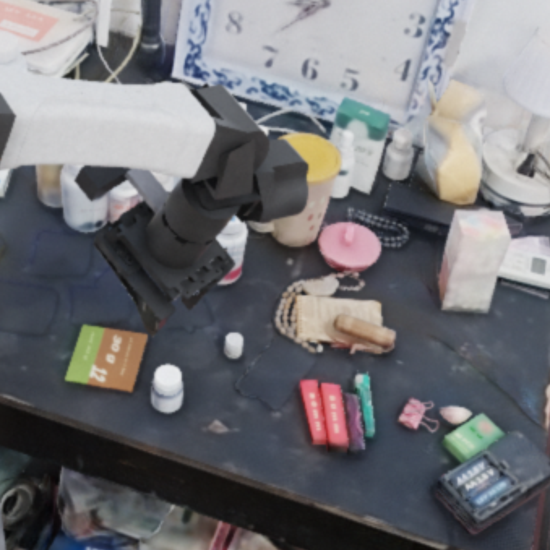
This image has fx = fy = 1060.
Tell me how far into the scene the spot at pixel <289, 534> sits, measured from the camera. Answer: 119.5 centimeters
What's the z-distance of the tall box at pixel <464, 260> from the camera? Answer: 120.1 centimeters
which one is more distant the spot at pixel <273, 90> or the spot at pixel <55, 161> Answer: the spot at pixel <273, 90>
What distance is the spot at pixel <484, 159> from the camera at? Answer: 137.8 centimeters
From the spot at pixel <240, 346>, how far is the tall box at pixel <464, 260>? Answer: 27.4 centimeters
